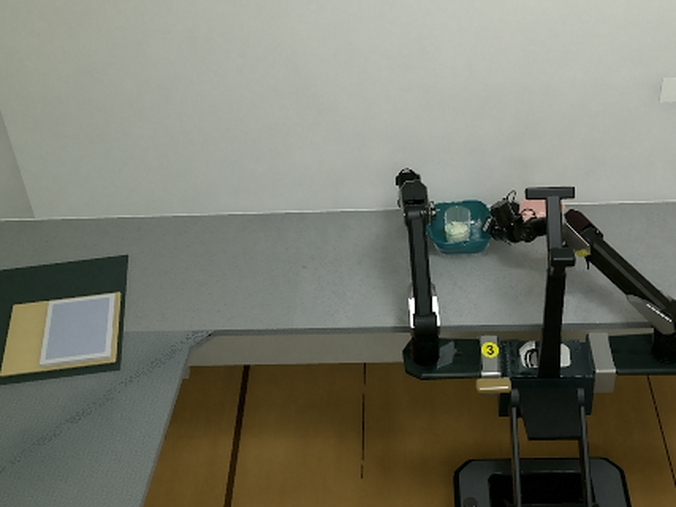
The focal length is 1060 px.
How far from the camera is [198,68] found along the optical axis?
320.8cm

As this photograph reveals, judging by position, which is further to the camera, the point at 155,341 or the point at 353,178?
the point at 353,178

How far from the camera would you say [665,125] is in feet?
10.719

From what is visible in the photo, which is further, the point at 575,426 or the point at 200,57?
the point at 200,57

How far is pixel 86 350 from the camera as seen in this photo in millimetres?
3065

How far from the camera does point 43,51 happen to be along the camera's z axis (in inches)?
125.69

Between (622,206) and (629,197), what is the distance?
38mm

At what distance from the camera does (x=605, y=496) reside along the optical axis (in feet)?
10.332

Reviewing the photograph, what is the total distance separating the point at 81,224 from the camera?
140.72 inches

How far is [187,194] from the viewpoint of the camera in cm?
351.7

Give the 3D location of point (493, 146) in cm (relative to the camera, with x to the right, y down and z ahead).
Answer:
(49.0, -33.8, 334.4)

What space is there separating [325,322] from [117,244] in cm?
80.1

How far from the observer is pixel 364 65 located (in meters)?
3.177

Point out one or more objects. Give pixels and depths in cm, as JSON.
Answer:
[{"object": "clear cup", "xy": [456, 230], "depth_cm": 328.8}, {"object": "tan rectangular slab", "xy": [30, 336], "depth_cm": 314.8}, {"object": "dark mat", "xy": [49, 278], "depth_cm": 336.5}]

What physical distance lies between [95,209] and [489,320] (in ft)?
4.575

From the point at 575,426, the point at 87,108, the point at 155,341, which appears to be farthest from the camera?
the point at 87,108

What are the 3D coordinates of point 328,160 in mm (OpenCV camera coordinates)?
(-30, -298, 3406)

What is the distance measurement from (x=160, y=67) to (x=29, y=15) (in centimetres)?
40.4
